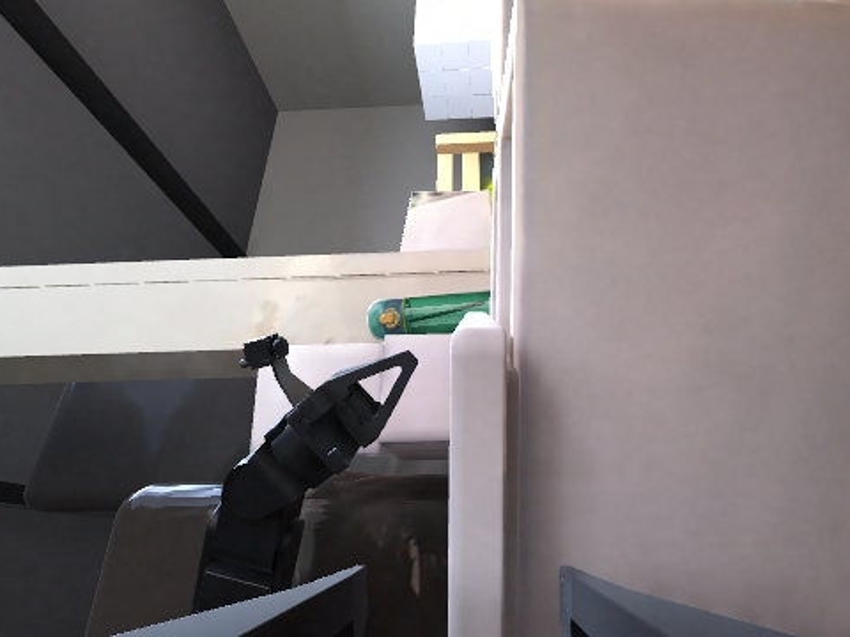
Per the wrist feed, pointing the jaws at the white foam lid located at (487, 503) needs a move up.
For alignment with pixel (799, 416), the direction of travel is right.
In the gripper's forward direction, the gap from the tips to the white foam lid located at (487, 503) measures 19 millimetres.
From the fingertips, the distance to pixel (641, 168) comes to 149 millimetres.
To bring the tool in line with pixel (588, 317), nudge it right.
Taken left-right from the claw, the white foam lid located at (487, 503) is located 7 millimetres to the right.
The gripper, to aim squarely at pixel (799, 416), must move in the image up.
